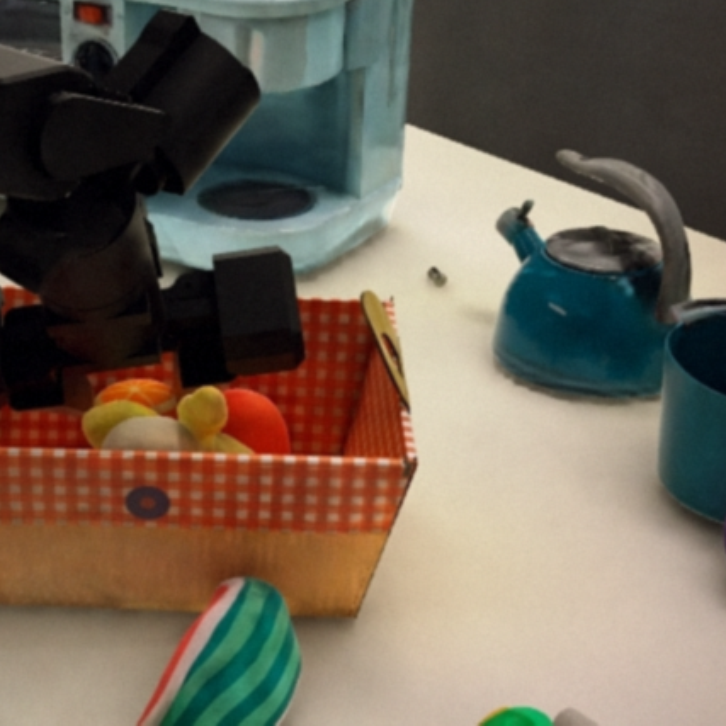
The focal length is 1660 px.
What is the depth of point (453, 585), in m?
0.831
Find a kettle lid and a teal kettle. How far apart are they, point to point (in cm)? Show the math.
Kettle lid: at (624, 252), depth ≈ 101.0 cm
Teal kettle: at (616, 332), depth ≈ 99.3 cm
Difference in the image plane ≈ 4.9 cm
Depth difference = 101.0 - 99.3 = 1.7 cm
Total distance = √(difference in the image plane² + depth difference²) = √(4.9² + 1.7²) = 5.2 cm
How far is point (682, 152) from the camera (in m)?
1.779
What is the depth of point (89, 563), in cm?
79.6
